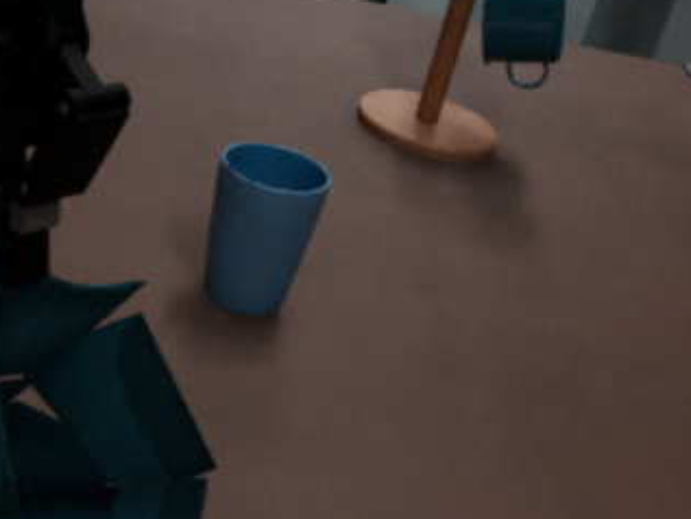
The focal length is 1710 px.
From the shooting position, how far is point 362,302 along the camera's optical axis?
50.50 inches

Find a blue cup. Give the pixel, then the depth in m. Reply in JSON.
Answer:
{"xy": [247, 230], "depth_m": 1.180}

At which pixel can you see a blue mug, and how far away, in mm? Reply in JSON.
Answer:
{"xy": [528, 18], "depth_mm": 1535}

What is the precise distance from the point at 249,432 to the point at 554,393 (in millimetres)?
258

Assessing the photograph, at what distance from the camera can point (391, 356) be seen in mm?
1219

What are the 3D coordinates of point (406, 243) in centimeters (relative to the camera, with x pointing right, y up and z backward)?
(4.9, 1.3, -139.5)

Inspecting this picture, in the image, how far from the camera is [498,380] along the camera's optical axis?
4.032 feet

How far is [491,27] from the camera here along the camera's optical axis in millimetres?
1541

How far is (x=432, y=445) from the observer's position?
1.13 meters

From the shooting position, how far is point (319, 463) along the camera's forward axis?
107.1 centimetres

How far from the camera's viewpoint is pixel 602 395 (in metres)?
1.25

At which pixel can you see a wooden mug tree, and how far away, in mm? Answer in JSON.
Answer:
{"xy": [391, 125], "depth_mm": 1580}

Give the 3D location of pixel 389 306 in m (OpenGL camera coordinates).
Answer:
(0.032, -0.035, -1.287)

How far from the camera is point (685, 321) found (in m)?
1.40

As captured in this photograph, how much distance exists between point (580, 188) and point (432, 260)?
10.64 inches

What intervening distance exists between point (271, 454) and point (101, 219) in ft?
1.01
